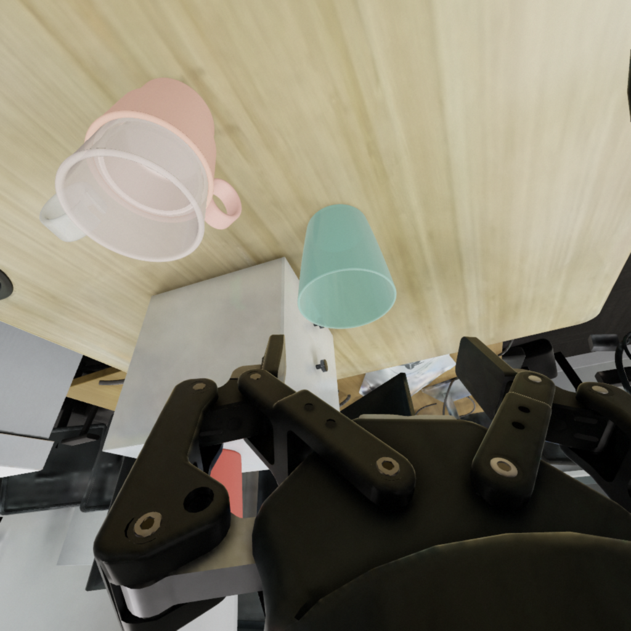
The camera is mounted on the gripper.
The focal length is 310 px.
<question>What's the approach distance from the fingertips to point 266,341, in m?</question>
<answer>~0.081 meters</answer>
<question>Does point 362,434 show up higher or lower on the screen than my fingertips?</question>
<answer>Lower</answer>
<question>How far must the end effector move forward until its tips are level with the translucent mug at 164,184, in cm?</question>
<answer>~5.9 centimeters</answer>
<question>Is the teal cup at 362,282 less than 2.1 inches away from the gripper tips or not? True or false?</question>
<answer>False</answer>
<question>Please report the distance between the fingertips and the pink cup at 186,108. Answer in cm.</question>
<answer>~15.8 centimeters</answer>
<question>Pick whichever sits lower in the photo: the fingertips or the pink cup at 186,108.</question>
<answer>The fingertips</answer>
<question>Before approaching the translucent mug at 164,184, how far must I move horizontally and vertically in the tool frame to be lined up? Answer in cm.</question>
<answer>Left by 12.5 centimeters, then up by 8.0 centimeters</answer>
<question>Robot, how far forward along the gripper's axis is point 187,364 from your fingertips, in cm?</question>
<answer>~8.7 centimeters</answer>
